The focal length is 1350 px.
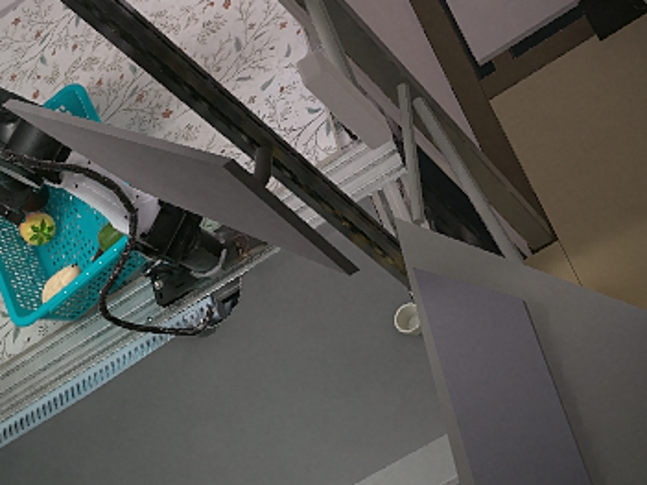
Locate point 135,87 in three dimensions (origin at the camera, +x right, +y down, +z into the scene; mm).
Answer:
(-312, -257, 2236)

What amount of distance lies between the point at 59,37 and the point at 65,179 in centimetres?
73.8

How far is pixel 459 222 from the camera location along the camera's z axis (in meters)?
2.07

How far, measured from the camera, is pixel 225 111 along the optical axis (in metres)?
1.33

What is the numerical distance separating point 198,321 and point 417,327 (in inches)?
15.07

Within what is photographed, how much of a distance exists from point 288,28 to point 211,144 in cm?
22.0

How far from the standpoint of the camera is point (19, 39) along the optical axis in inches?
96.18

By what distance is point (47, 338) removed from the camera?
211.5cm

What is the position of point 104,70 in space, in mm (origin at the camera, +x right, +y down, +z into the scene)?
(-374, -292, 2292)

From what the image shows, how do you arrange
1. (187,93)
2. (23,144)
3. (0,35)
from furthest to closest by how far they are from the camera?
(0,35), (23,144), (187,93)

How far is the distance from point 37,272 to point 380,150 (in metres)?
0.60

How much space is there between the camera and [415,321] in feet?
5.82

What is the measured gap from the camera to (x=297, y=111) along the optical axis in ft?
6.67

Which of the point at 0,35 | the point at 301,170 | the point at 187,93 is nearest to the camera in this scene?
the point at 187,93

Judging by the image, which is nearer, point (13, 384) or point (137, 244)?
point (137, 244)

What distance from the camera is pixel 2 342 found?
7.062 ft

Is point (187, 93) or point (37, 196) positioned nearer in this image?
point (187, 93)

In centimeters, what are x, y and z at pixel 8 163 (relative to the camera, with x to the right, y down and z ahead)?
(-38.9, -9.8, 166.4)

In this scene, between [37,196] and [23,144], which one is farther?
[37,196]

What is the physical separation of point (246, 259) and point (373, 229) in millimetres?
445

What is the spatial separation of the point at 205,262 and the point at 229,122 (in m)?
0.61

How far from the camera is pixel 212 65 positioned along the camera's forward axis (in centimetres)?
216.5

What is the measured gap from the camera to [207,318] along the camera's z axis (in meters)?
1.92
